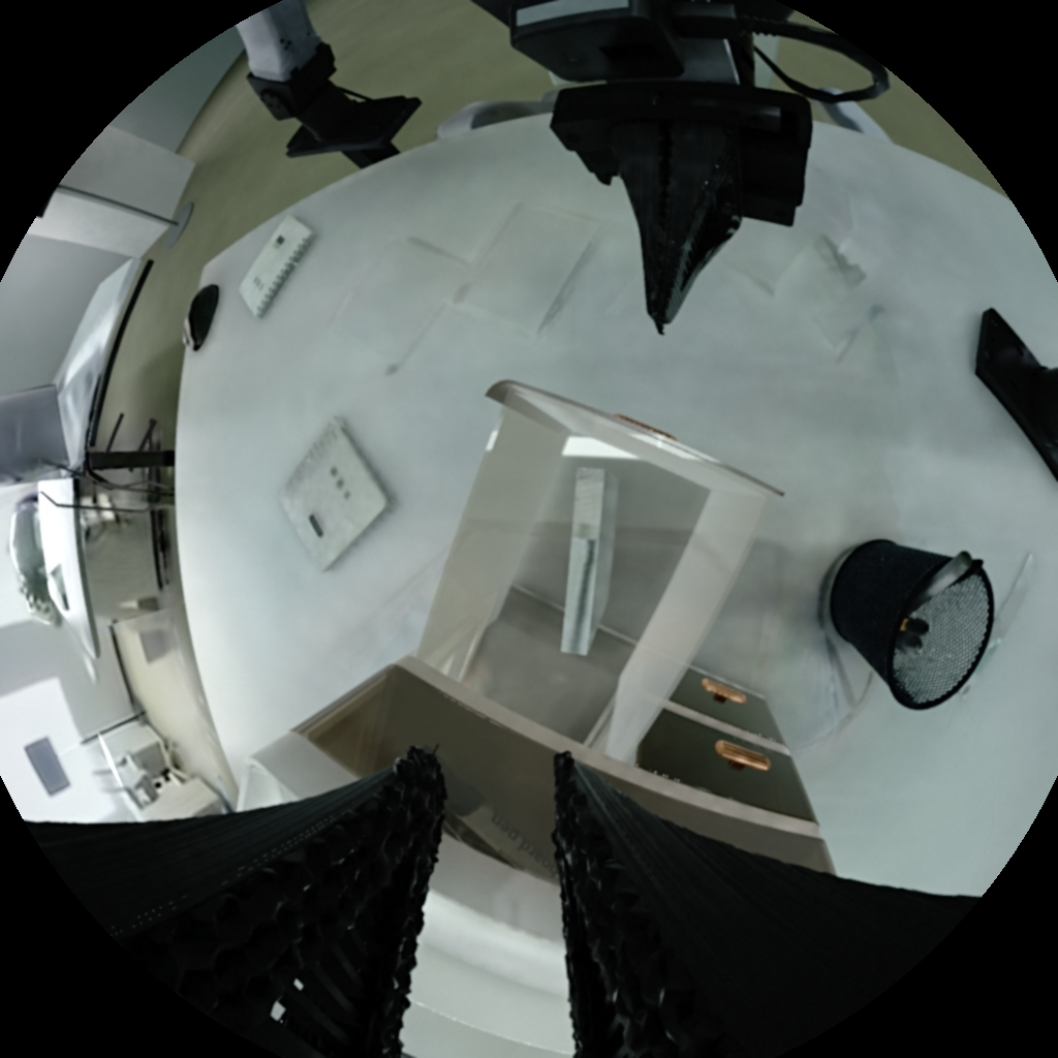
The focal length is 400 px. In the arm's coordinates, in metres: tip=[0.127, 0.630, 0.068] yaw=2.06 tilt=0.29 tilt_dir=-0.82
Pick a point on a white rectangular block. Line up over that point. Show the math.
White rectangular block: pixel (586, 619)
Going straight down, the gripper lands at: (581, 622)
Offset right in the image ≈ 0.002 m
Offset up in the image ≈ 0.001 m
Image right, in the arm's axes = (cos(yaw), sin(yaw)) = (cos(2.06), sin(2.06)) = (-0.470, 0.883)
Image up, in the arm's axes = (-sin(yaw), cos(yaw)) = (-0.883, -0.470)
Move = offset right * image right + offset up * image up = 0.002 * (-0.470, 0.883) + 0.001 * (-0.883, -0.470) = (-0.002, 0.001) m
Target = tip + move = (0.127, 0.630) + (-0.002, 0.001) = (0.125, 0.631) m
Distance to move = sqrt((-0.002)^2 + 0.001^2) = 0.002 m
Lined up already (within 0.02 m)? 0.002 < 0.02, so yes
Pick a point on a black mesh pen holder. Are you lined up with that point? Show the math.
Black mesh pen holder: pixel (854, 613)
Going straight down, the gripper lands at: (581, 622)
Offset right in the image ≈ 0.163 m
Offset up in the image ≈ -0.014 m, after correcting for the viewing angle (in raw pixels, the point is above the landing spot)
Image right, in the arm's axes = (cos(yaw), sin(yaw)) = (cos(2.06), sin(2.06)) = (-0.470, 0.883)
Image up, in the arm's axes = (-sin(yaw), cos(yaw)) = (-0.883, -0.470)
Move = offset right * image right + offset up * image up = 0.163 * (-0.470, 0.883) + (-0.014) * (-0.883, -0.470) = (-0.064, 0.151) m
Target = tip + move = (0.127, 0.630) + (-0.064, 0.151) = (0.063, 0.781) m
Distance to move = sqrt((-0.064)^2 + 0.151^2) = 0.164 m
Lined up (within 0.02 m)? 0.164 >= 0.02, so no
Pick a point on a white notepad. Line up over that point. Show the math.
White notepad: pixel (330, 472)
Going straight down, the gripper lands at: (581, 622)
Offset right in the image ≈ -0.230 m
Offset up in the image ≈ 0.069 m
Image right, in the arm's axes = (cos(yaw), sin(yaw)) = (cos(2.06), sin(2.06)) = (-0.470, 0.883)
Image up, in the arm's axes = (-sin(yaw), cos(yaw)) = (-0.883, -0.470)
Move = offset right * image right + offset up * image up = -0.230 * (-0.470, 0.883) + 0.069 * (-0.883, -0.470) = (0.047, -0.236) m
Target = tip + move = (0.127, 0.630) + (0.047, -0.236) = (0.174, 0.394) m
Distance to move = sqrt(0.047^2 + (-0.236)^2) = 0.241 m
Lined up already (within 0.02 m)? 0.241 >= 0.02, so no
